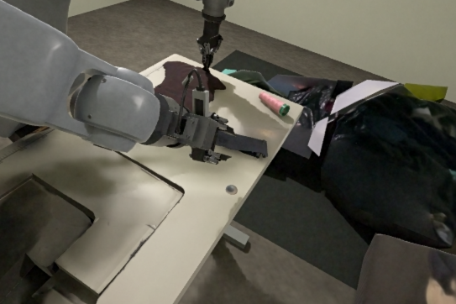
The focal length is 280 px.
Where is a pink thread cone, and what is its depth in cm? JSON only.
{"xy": [278, 106], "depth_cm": 82.3}
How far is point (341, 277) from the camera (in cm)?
127.0
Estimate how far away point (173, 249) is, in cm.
49.7
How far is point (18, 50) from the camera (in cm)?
24.5
